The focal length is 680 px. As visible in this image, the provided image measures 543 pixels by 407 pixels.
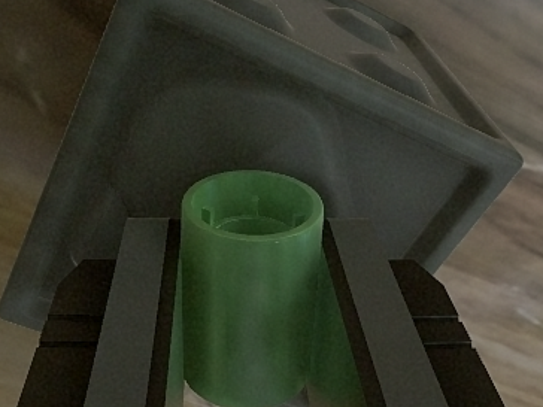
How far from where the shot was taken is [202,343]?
77mm

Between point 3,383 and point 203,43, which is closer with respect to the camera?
point 203,43

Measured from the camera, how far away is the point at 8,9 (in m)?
0.125

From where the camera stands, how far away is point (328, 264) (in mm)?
73

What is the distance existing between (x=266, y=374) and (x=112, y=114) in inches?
1.43

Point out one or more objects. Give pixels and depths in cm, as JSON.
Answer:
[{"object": "green cylinder", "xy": [231, 246], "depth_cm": 6.9}]

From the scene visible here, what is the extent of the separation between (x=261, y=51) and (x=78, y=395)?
4.2cm

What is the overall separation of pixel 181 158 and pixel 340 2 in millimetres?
57

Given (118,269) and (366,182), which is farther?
(366,182)

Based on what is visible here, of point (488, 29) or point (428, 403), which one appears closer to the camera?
point (428, 403)

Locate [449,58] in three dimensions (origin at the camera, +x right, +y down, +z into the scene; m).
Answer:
(0.034, -0.028, 0.138)

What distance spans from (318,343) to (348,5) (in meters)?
0.071

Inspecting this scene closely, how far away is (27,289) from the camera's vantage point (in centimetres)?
9.3

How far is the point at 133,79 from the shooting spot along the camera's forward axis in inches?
3.21

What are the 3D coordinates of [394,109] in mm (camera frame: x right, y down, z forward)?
(14, -11, 83)

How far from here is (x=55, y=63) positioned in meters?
0.131

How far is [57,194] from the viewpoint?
0.085m

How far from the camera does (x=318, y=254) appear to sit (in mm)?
76
